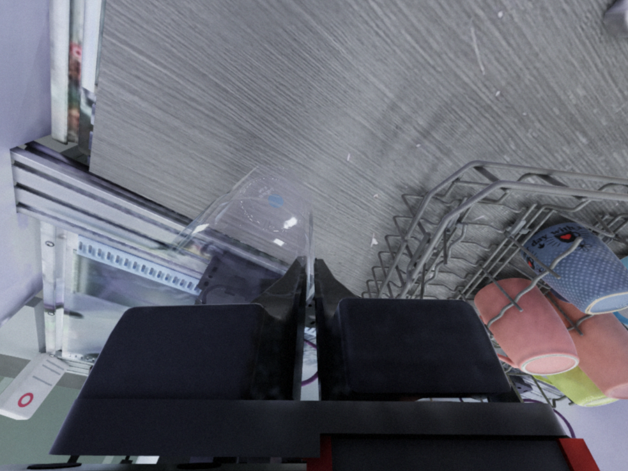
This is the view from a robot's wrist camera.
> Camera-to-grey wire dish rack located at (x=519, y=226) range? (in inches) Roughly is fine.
Looks like 11 inches.
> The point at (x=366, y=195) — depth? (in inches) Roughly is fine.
I'd estimate 11 inches.
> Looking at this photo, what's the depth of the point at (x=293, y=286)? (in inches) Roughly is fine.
Roughly 4 inches.
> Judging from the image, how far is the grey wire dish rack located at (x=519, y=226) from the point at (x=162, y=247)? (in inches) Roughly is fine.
My estimate is 18 inches.
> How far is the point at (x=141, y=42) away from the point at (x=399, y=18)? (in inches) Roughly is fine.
Somewhere around 8 inches.
